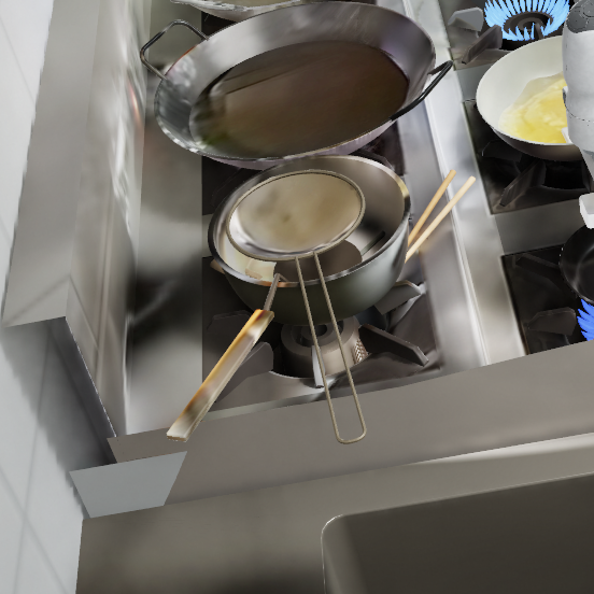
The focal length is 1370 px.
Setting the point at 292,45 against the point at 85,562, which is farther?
the point at 292,45

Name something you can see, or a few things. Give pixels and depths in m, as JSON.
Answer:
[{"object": "large wok", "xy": [231, 113], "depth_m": 2.054}, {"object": "long utensil", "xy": [282, 271], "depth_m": 1.817}, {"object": "wire skimmer", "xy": [284, 221], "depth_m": 1.809}, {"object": "wooden chopstick", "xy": [449, 177], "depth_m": 1.934}]

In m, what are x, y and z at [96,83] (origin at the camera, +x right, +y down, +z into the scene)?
(-0.277, -0.295, 1.891)

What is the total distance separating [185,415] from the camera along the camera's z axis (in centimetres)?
146.4

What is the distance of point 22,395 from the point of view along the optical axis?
1.569 m

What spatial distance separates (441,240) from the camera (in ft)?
6.067

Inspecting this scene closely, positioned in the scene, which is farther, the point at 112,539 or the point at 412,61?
the point at 412,61

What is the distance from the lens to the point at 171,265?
1924 millimetres

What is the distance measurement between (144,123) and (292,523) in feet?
2.709

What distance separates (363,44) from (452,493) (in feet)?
2.648

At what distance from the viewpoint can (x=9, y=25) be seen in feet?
5.920

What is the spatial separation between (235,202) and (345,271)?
0.223 meters

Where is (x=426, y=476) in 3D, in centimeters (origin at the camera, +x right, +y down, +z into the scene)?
(15.7, 21.7, 165.6)

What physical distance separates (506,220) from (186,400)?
1.919 feet

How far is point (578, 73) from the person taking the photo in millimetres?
1610

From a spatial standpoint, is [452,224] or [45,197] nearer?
[45,197]

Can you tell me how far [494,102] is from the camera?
2.138m

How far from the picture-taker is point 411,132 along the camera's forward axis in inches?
80.54
